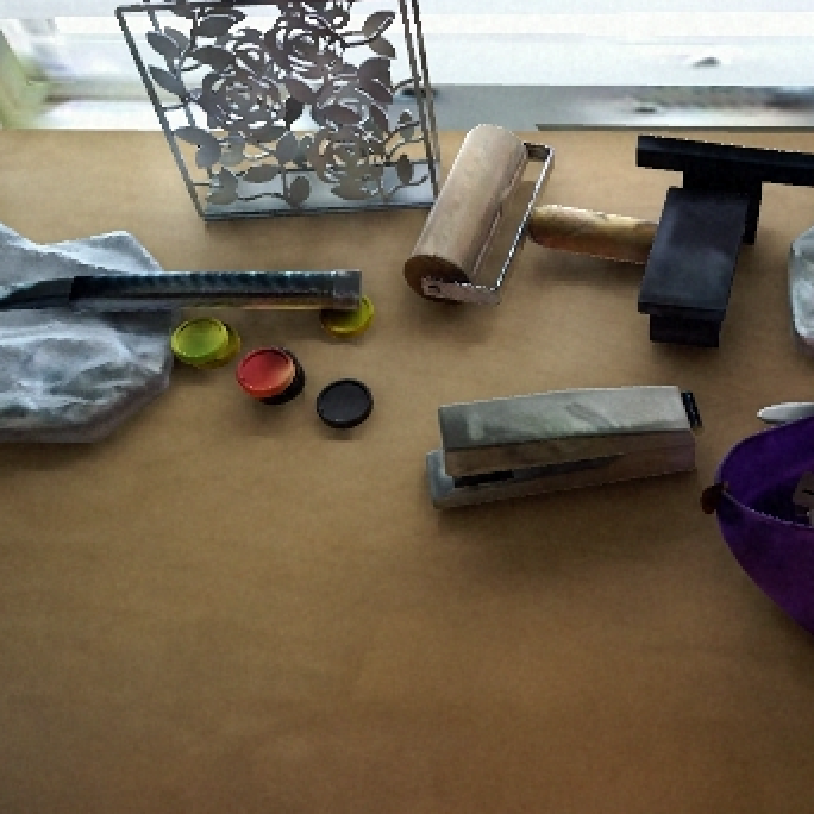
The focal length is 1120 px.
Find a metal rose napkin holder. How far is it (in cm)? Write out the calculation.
Pixel: (289, 193)
Endpoints: (147, 93), (428, 76)
Size in pixels = sqrt((428 - 147)^2 + (93 - 76)^2) = 282 px
Actual size ≈ 16.1 cm
Depth = focal length * actual size / size in pixels = 1120 * 16.1 / 282 = 63.9 cm
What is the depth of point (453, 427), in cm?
54.7
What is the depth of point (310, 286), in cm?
64.5
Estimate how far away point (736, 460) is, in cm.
53.6
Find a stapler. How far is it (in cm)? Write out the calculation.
Pixel: (615, 422)
Endpoints: (426, 459), (699, 416)
Size in pixels = sqrt((699 - 426)^2 + (459 - 416)^2) = 276 px
Actual size ≈ 14.3 cm
Depth = focal length * actual size / size in pixels = 1120 * 14.3 / 276 = 58.0 cm
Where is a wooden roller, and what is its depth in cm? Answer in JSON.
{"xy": [455, 215], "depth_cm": 64.9}
